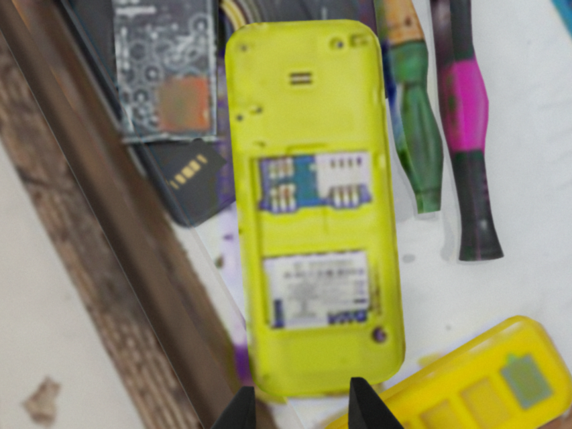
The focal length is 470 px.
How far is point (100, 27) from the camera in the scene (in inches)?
6.18

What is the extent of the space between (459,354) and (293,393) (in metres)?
0.054

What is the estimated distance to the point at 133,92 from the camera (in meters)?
0.154

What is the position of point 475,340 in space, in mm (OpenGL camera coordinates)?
(61, -41, -152)

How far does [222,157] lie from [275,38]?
0.041 m

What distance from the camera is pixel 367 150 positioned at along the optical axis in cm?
14.1

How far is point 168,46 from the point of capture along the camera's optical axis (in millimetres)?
153

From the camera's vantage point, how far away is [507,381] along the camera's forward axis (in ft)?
0.479

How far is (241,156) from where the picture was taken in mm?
140

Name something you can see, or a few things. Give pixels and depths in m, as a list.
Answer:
- yellow green phone [332, 201]: 0.141 m
- black magenta screwdriver [465, 116]: 0.140 m
- green screwdriver [420, 141]: 0.139 m

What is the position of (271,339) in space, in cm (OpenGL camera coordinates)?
(-0.4, -3.7, -14.1)

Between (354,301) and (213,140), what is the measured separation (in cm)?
6.9

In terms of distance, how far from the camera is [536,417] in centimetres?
14.6

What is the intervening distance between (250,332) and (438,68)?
0.326 feet

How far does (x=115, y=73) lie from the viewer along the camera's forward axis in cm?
15.7
